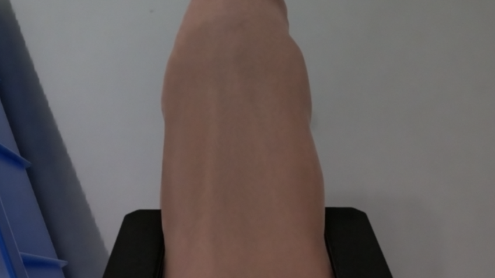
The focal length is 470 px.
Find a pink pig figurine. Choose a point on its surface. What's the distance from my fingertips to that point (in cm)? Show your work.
Where the fingertips would meet: pixel (245, 262), depth: about 8.3 cm
Pink pig figurine: pixel (242, 240), depth: about 6.8 cm
Ahead = object depth - fingertip depth = 6.8 - 8.3 = -1.5 cm
Right of the fingertips: about -0.1 cm
Down from the fingertips: about -0.9 cm
Distance = sqrt(ahead^2 + right^2 + down^2) = sqrt((-1.5)^2 + (-0.1)^2 + (-0.9)^2) = 1.8 cm
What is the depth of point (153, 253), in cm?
7.3
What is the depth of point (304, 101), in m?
0.083
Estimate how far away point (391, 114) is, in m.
0.223
